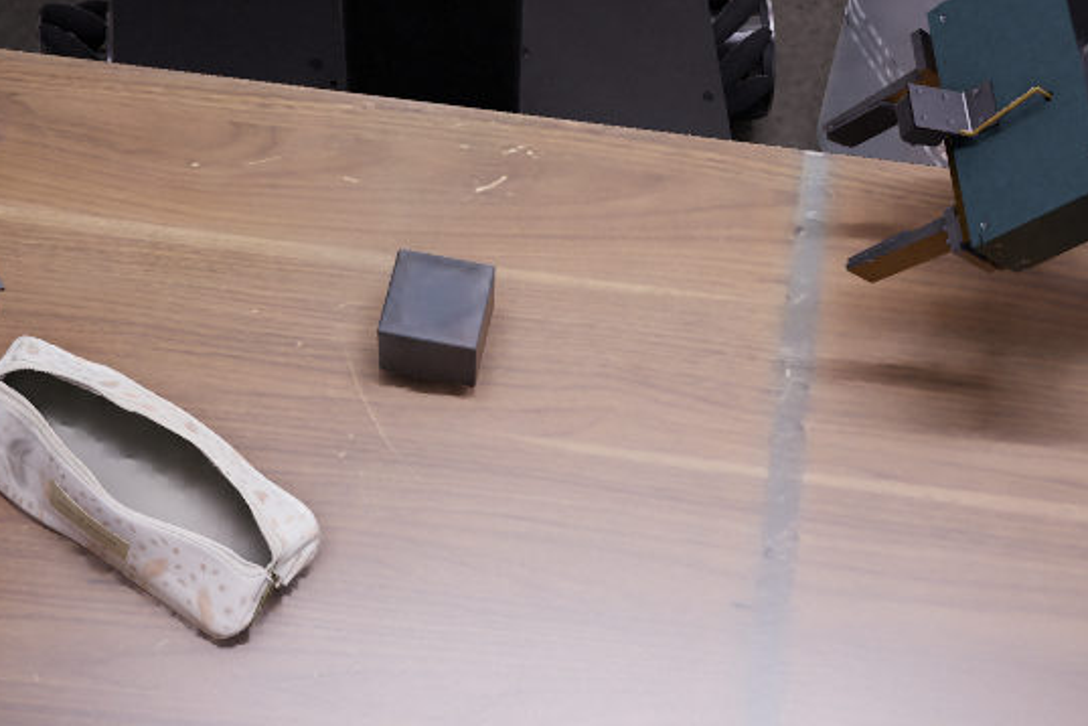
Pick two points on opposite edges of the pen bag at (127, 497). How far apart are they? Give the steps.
Physical span ≈ 9.0 cm
Endpoints: (92, 553), (182, 411)
Span in the image = sqrt((182 - 92)^2 + (553 - 411)^2) = 168 px
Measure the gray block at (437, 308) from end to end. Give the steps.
Physical span ≈ 7.2 cm
Endpoints: (424, 379), (447, 257)
Span in the image = sqrt((447 - 424)^2 + (379 - 257)^2) = 124 px
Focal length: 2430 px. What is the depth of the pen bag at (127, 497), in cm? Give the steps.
Distance from the camera = focal length * physical span / span in the image = 2430 * 9.0 / 168 = 130.2 cm
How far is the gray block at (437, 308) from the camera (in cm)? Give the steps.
Distance from the camera = focal length * physical span / span in the image = 2430 * 7.2 / 124 = 141.1 cm
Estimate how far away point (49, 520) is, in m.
1.315
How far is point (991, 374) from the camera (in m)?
1.412
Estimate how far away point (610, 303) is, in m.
1.415
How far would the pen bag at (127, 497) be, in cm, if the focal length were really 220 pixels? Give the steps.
Distance from the camera = focal length * physical span / span in the image = 220 * 9.0 / 168 = 11.8 cm
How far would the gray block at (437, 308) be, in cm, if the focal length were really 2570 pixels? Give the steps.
Distance from the camera = focal length * physical span / span in the image = 2570 * 7.2 / 124 = 149.2 cm
